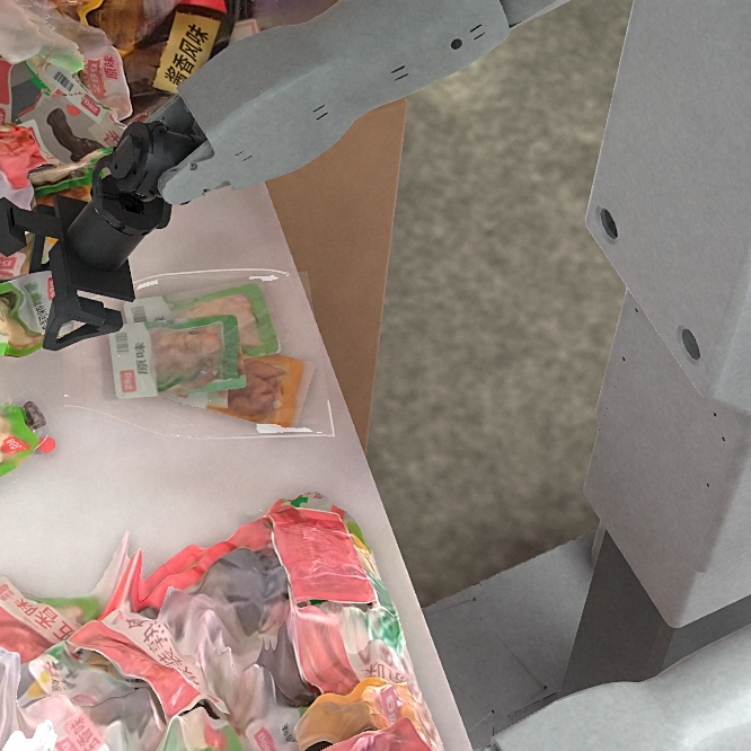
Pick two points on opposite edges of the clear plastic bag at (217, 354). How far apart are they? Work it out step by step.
Real size ≈ 25.5 cm
Edges: (56, 359), (321, 351)
Size in the image = √((321 − 56)² + (359 − 351)²) = 265 px
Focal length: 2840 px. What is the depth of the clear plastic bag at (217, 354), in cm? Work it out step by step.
Depth = focal length × real size ÷ size in the image = 2840 × 25.5 ÷ 265 = 273.3 cm
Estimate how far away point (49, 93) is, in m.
2.743
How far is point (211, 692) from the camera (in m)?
2.445
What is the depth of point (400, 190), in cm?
370.2
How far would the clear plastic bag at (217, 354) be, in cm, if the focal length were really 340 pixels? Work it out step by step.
Depth = focal length × real size ÷ size in the image = 340 × 25.5 ÷ 265 = 32.7 cm
